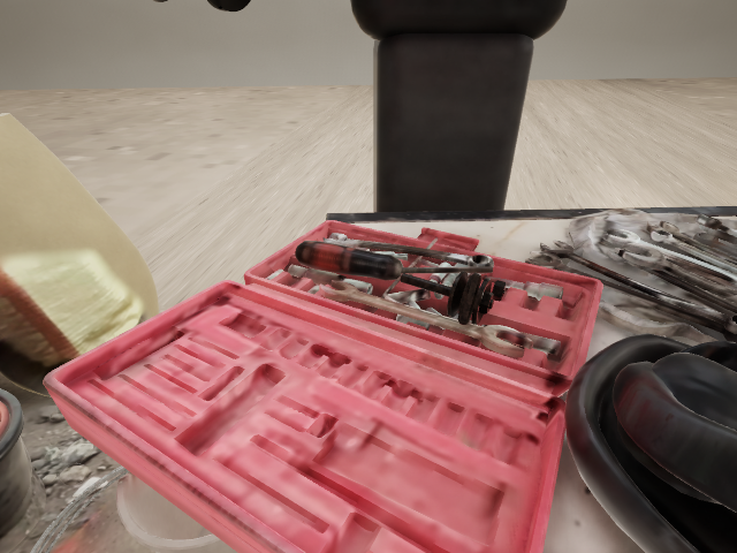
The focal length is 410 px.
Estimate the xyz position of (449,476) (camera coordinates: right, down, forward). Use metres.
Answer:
(0.036, 0.089, 0.182)

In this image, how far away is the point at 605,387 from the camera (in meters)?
0.195

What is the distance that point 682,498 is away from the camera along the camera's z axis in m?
0.176

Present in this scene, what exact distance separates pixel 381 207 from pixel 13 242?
2.894 ft

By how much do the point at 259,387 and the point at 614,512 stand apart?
0.176 meters

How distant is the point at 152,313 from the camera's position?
124.7 cm

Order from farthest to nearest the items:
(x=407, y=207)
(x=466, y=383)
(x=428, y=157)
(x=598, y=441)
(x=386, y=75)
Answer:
(x=407, y=207) > (x=428, y=157) > (x=386, y=75) > (x=466, y=383) > (x=598, y=441)

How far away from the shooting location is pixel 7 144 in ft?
3.283

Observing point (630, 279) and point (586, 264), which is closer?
point (630, 279)

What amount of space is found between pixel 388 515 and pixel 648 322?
230mm

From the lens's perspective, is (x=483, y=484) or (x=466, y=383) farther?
(x=466, y=383)

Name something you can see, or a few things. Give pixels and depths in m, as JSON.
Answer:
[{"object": "open end wrench", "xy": [645, 250], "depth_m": 0.363}, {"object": "dark bolt", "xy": [481, 295], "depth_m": 0.255}, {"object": "dark wrench", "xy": [565, 249], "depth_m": 0.374}]

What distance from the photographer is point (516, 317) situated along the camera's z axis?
0.277 m

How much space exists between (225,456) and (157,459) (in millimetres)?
27

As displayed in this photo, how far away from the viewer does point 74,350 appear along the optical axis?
39.65 inches

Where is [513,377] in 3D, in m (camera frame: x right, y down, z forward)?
(0.081, 0.056, 0.228)

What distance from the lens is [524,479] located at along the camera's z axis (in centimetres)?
18.0

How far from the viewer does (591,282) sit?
0.303 m
